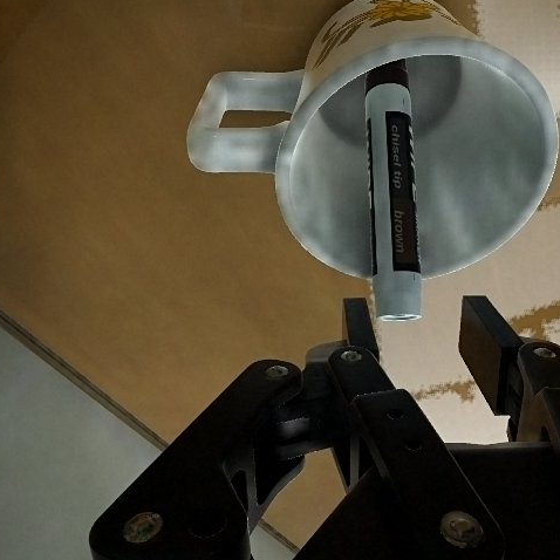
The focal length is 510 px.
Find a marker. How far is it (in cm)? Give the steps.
Location: (393, 261)
Edges: (386, 83), (399, 320)
Span in pixels = sqrt((399 - 386)^2 + (320 - 83)^2) = 237 px
Actual span: about 9.4 cm
Distance from the camera = focal length * actual span / span in pixels = 510 * 9.4 / 237 = 20.2 cm
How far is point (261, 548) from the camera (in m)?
0.62
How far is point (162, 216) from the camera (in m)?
0.29
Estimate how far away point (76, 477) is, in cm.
37.9
